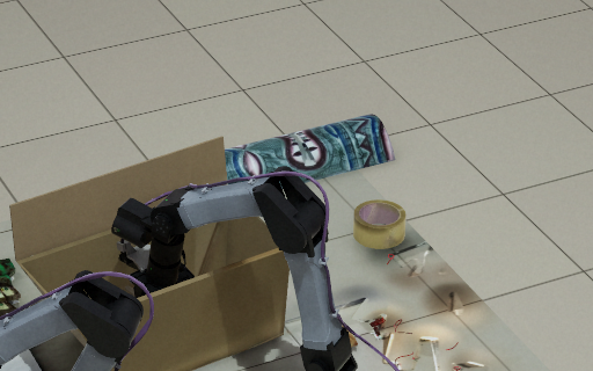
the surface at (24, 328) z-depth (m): 3.5
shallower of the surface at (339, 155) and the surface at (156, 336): surface at (156, 336)
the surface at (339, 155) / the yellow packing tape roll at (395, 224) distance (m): 0.3
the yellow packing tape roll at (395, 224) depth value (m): 4.3
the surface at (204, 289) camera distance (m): 3.8
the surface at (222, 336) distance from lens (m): 3.9
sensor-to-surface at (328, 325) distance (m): 3.7
